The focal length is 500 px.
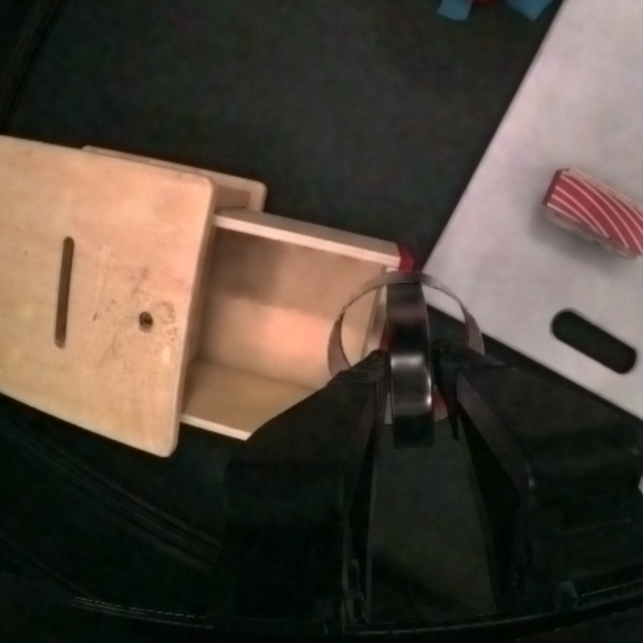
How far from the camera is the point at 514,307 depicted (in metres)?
0.32

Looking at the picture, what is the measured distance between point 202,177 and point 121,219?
1.88 inches

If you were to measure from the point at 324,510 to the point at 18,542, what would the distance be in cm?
54.2

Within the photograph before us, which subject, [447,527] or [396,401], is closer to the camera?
[396,401]

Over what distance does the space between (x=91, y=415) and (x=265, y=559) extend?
0.23m

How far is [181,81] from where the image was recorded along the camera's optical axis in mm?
318

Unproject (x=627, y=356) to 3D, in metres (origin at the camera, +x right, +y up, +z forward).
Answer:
(0.227, -0.029, 0.323)

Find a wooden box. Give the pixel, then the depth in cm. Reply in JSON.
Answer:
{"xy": [149, 274], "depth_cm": 23.5}

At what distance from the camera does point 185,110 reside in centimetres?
32.2

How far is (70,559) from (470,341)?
18.57 inches

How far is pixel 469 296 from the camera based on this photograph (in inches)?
12.61

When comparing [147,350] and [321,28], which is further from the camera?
[321,28]

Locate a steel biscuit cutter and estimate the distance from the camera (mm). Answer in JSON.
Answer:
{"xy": [421, 397], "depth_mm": 135}

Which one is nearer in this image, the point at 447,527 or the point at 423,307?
the point at 423,307

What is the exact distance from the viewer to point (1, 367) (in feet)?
0.86

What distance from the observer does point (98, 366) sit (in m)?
0.25

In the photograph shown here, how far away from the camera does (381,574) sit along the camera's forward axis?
0.36 metres

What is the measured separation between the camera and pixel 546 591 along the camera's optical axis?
6.0 cm

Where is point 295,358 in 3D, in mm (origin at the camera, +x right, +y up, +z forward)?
(-18, -25, 337)
